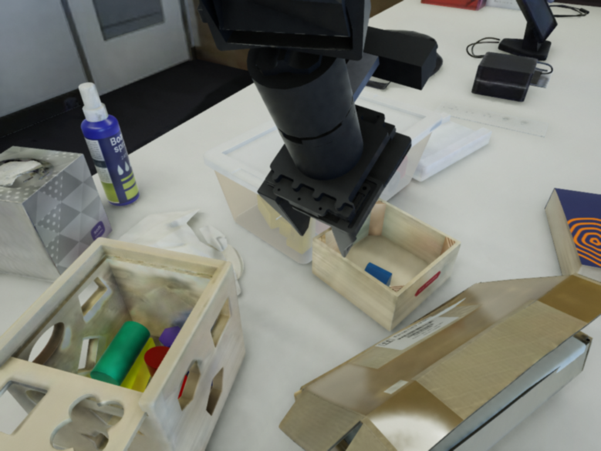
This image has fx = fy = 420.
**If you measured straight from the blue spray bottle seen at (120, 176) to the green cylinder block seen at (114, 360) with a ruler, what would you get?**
About 34.5 cm.

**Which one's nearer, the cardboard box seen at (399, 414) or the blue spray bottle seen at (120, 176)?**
Going with the cardboard box.

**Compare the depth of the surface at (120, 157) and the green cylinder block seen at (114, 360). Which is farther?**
The surface at (120, 157) is deeper.

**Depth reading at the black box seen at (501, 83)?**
Estimated at 98.3 cm.

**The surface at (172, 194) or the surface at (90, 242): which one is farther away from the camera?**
That would be the surface at (172, 194).

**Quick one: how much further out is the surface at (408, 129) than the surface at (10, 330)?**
The surface at (408, 129) is farther by 30.1 cm.

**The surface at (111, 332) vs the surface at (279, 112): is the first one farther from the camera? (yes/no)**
Yes

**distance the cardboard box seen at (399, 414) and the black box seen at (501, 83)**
The distance is about 93.7 cm.

